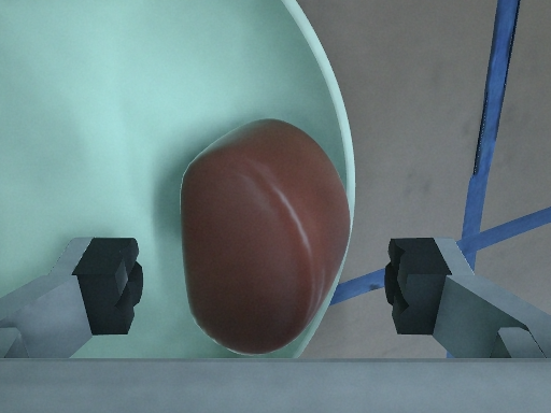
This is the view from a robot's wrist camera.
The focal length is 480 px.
<question>need distance pixel <126, 54> to pixel <351, 267>
Answer in millimeters.</question>
<answer>122</answer>
<question>I'd like the distance from the camera to pixel <180, 182>. Answer in millimeters.</question>
<answer>145</answer>
<question>Nearer to camera: pixel <46, 128>, or pixel <282, 353>?</question>
<answer>pixel <46, 128></answer>
<question>Would you say pixel <333, 259> is behind pixel <351, 267>, depth-wise, from the camera's view? Answer yes or no.</question>
<answer>No</answer>
<question>the camera and pixel <126, 54> more than 90mm apart? Answer yes or no.</question>
<answer>Yes</answer>
<question>distance from camera to pixel <259, 289> in millimeters?</question>
<answer>119</answer>
<question>Now find how far pixel <282, 353> is from pixel <259, 289>. Answer in millimeters.</question>
<answer>59</answer>
